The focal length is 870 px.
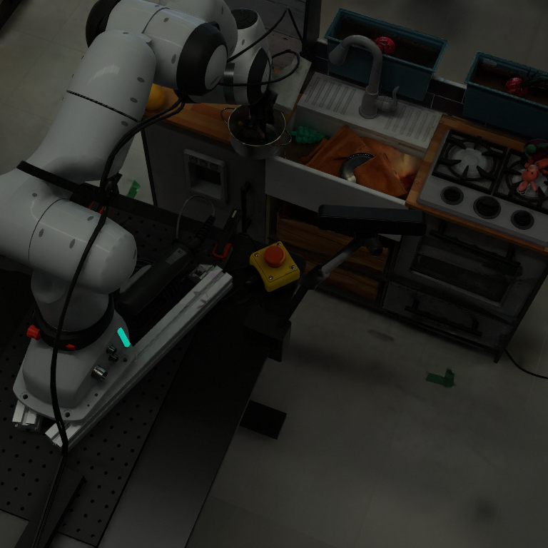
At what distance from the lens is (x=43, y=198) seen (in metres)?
1.204

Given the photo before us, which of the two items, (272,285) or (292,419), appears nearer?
(272,285)

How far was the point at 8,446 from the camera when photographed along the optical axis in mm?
1482

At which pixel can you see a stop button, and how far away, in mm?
[275, 277], 1611 mm

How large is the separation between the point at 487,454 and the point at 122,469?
3.670 feet

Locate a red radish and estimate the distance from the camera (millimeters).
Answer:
(517, 83), 1891 millimeters

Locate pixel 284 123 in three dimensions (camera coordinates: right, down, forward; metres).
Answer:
(0.023, -0.336, 1.954)

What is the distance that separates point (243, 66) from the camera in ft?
5.377

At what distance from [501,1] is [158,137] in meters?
1.565

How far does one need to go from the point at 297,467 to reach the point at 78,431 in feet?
2.867

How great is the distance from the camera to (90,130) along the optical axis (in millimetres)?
1181

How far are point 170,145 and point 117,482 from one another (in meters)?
0.959

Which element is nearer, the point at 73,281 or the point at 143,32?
the point at 73,281

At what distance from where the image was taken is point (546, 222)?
74.42 inches

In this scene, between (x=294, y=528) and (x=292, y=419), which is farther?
(x=292, y=419)

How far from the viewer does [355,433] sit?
2258 mm

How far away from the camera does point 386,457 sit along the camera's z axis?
2.227 metres

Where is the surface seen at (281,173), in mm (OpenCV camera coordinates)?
(17, -234, 2030)

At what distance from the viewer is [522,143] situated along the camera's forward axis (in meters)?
2.018

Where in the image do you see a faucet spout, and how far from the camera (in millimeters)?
[339,58], 1941 millimeters
